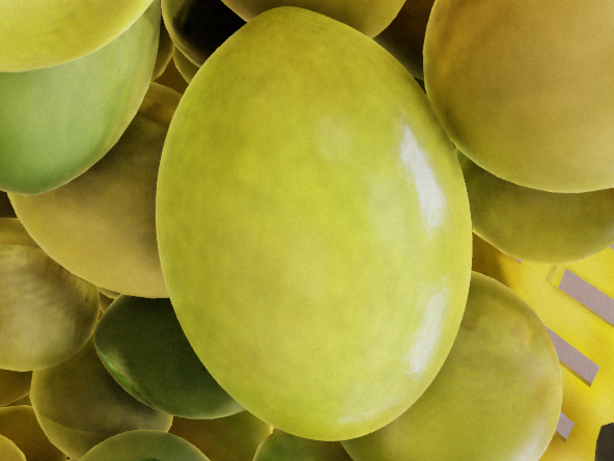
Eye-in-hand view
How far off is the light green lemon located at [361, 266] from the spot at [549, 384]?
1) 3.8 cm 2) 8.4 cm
2) 8.4 cm
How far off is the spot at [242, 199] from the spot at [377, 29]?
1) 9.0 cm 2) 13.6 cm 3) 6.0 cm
3) 6.0 cm
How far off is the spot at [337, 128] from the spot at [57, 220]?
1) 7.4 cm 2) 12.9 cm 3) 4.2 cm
1) 7.4 cm
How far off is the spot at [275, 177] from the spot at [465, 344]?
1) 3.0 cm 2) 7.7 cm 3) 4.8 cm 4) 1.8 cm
2) 7.7 cm
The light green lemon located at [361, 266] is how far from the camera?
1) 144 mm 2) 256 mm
1) 144 mm
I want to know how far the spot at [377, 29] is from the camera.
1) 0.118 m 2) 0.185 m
2) 0.185 m
